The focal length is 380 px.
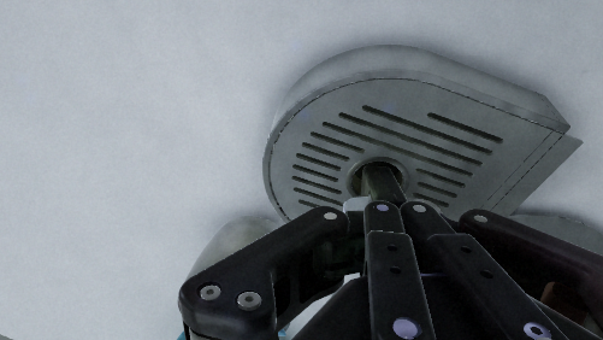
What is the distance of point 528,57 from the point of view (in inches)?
6.03

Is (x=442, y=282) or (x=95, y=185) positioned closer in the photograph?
(x=442, y=282)

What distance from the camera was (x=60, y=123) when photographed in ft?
0.651

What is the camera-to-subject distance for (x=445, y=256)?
9.6 centimetres

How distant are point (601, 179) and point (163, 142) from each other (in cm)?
22.2

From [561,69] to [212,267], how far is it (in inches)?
6.17

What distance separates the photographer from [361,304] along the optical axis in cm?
8.8

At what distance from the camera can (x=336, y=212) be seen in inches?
4.83

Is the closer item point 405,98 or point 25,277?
point 405,98

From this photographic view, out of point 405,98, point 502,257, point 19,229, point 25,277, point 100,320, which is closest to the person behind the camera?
point 502,257

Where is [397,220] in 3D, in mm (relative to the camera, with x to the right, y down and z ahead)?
(30, 16, 119)

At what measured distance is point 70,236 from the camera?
259 millimetres

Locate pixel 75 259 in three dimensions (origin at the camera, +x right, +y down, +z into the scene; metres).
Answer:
(-0.166, 0.066, 0.275)

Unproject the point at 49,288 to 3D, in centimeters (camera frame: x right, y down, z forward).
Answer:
(-20.4, 9.6, 30.4)

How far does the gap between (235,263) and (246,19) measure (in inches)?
4.09

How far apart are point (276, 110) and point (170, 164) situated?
0.235ft

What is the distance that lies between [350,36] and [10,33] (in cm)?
15.3

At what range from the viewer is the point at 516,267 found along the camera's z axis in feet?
0.394

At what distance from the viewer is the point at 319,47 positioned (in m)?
0.159

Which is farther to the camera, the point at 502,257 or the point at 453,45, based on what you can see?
the point at 453,45

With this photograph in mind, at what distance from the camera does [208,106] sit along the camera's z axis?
183 mm

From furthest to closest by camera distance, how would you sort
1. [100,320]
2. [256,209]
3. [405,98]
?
1. [100,320]
2. [256,209]
3. [405,98]

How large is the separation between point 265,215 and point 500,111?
13.7 cm
